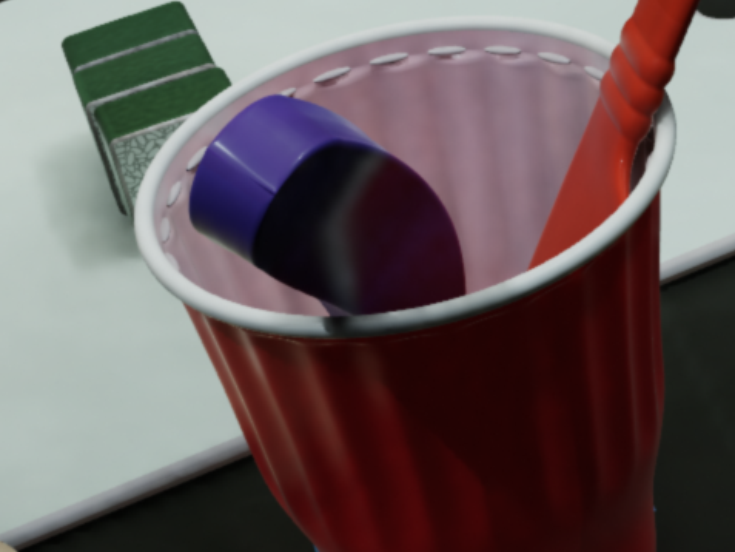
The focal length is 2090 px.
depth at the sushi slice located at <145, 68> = 571 millimetres.
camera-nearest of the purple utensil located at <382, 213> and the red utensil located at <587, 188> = The purple utensil.
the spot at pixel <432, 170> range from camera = 429 millimetres.
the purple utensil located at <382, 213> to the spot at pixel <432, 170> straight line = 102 millimetres.
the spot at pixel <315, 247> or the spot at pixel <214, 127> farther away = The spot at pixel <214, 127>.
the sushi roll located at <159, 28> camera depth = 588 millimetres.
